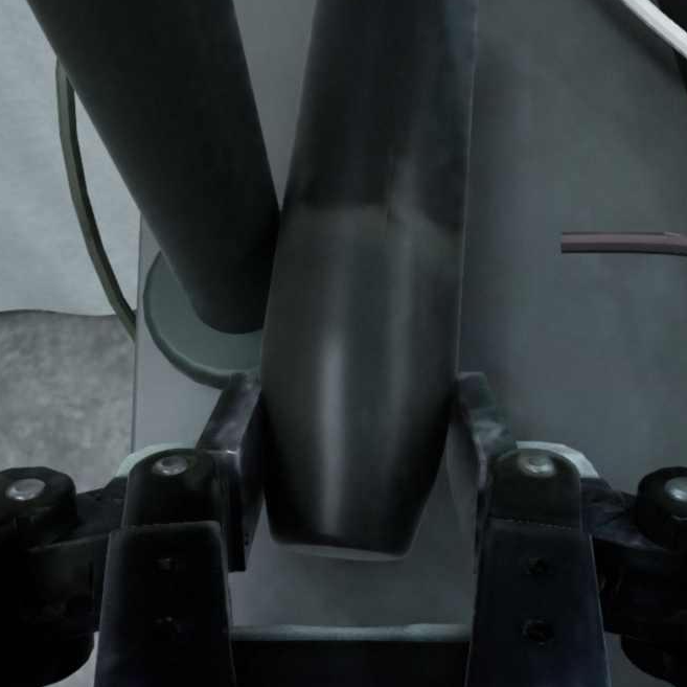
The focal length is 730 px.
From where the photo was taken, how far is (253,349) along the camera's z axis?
0.177 metres

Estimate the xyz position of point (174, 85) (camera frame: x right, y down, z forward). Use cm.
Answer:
(-2.4, -3.6, 10.3)

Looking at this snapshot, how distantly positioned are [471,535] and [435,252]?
5.2cm

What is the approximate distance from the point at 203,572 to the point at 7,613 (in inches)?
1.71

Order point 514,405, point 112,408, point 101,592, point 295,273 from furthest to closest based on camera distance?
point 112,408
point 514,405
point 295,273
point 101,592

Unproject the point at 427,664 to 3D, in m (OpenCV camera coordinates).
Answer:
(0.008, 0.031, 0.070)

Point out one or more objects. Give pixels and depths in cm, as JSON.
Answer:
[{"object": "black cylinder", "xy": [375, 257], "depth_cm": 13.1}]

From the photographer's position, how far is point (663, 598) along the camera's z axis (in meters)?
0.095

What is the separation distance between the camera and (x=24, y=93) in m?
0.798

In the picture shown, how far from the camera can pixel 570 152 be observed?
0.680 feet

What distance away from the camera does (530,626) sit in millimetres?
66

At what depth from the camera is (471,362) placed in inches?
7.28

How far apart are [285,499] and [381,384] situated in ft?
0.083

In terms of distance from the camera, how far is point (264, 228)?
14.7 centimetres

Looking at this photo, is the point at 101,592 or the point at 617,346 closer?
the point at 101,592

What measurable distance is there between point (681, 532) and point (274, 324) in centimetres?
7.6

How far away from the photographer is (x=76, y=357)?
122.6 cm
